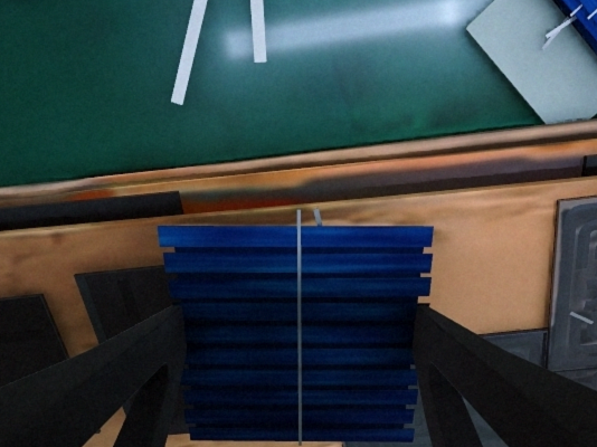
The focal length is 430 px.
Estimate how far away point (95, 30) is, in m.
0.179
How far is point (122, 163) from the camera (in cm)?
19.7
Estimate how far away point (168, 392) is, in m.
0.099
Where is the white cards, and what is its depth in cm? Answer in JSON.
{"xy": [556, 81], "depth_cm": 17.8}
